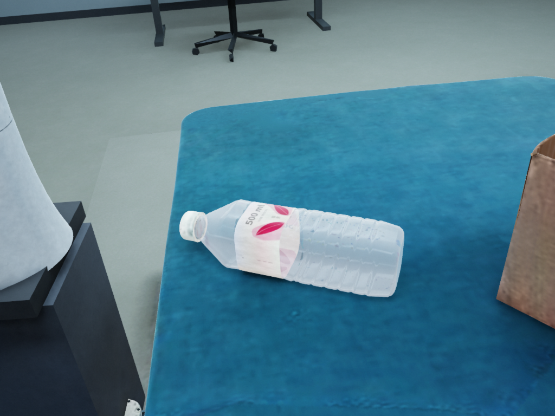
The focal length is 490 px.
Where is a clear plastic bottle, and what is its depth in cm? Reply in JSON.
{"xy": [318, 253], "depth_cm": 43.6}
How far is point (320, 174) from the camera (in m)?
0.653
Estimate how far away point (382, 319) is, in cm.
43.0
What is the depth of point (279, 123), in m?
0.803
